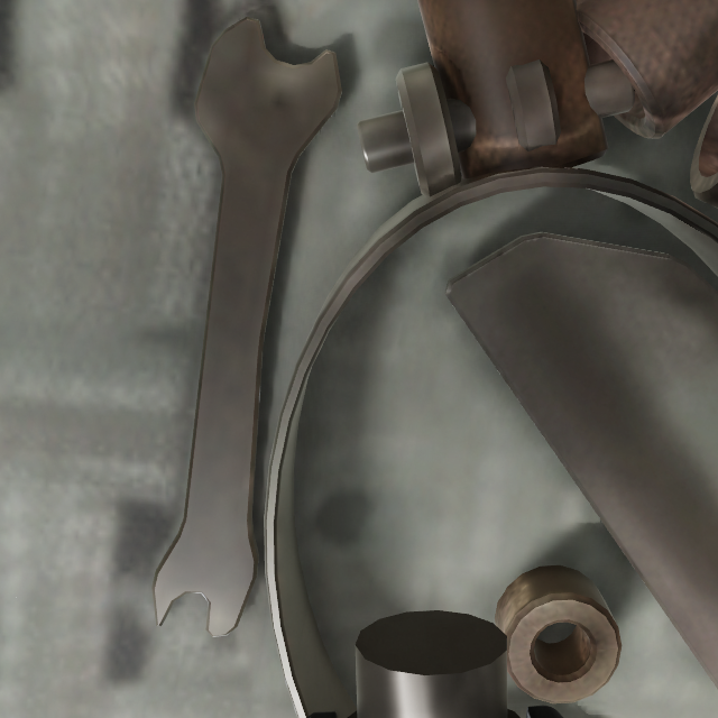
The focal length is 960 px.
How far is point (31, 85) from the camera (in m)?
0.17
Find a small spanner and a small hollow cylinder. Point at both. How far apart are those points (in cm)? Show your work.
Small spanner: at (238, 99), depth: about 17.0 cm
Small hollow cylinder: at (572, 656), depth: about 18.9 cm
Offset in the image plane: about 12.1 cm
Depth offset = 18.9 - 17.0 = 1.9 cm
Straight-line distance = sqrt(offset in the image plane^2 + depth offset^2) = sqrt(12.1^2 + 1.9^2) = 12.2 cm
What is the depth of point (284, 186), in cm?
17.3
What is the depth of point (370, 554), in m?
0.19
